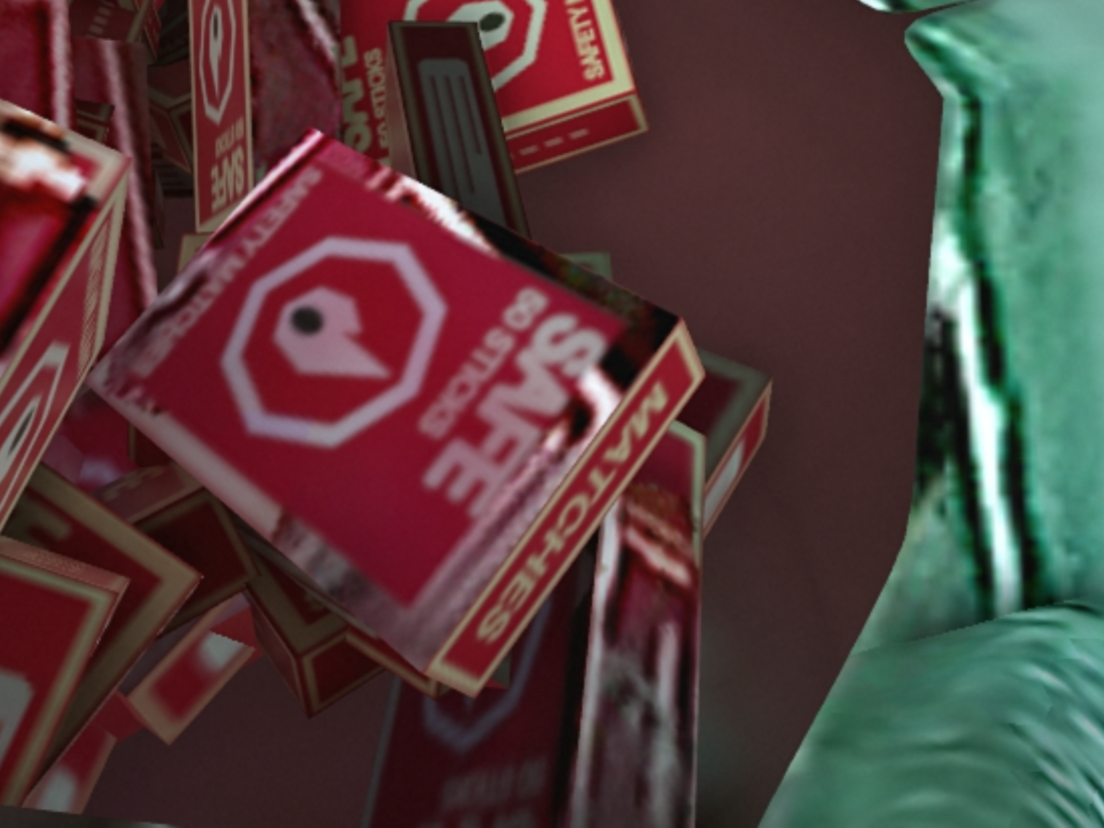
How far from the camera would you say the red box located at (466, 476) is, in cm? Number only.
13.8
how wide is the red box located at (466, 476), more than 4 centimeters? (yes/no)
yes
